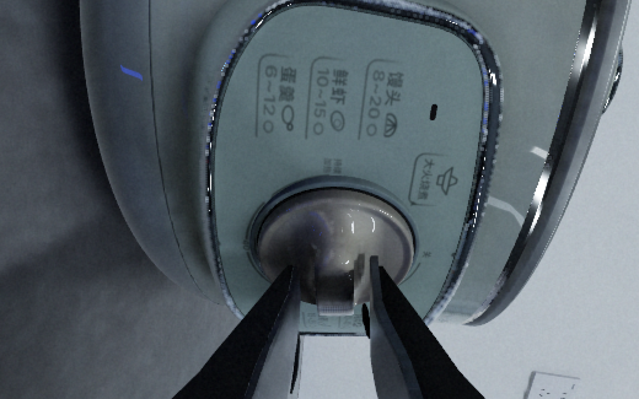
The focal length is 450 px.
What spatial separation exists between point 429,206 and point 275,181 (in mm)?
37

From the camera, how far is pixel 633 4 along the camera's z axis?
2.010ft

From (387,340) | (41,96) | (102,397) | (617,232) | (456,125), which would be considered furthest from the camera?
(617,232)

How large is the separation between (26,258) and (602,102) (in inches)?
6.00

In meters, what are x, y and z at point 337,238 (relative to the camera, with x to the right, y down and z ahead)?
(0.004, 0.009, 0.099)

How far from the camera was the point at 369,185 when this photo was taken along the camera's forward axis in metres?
0.10

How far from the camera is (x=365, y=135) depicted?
97 mm

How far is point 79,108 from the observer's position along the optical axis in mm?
140

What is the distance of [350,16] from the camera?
0.09 m

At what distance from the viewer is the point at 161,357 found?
0.749 ft

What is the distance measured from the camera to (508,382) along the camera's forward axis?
34.42 inches

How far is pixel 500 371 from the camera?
2.847ft

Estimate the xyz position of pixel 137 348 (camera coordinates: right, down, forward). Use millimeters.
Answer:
(-79, 64, 201)

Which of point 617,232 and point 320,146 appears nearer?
point 320,146

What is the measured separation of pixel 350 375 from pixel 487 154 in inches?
35.70

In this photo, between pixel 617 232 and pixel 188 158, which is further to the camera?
pixel 617 232

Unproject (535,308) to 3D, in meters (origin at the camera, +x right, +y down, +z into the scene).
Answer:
(0.398, 0.201, 0.808)

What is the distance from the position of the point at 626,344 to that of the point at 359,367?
0.50 meters

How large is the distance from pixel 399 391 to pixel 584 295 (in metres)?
0.86

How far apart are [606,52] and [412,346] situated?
76 mm

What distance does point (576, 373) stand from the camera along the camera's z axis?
844mm

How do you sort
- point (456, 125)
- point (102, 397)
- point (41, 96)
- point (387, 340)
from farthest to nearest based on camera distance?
1. point (102, 397)
2. point (41, 96)
3. point (456, 125)
4. point (387, 340)

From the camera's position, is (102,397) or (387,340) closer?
(387,340)
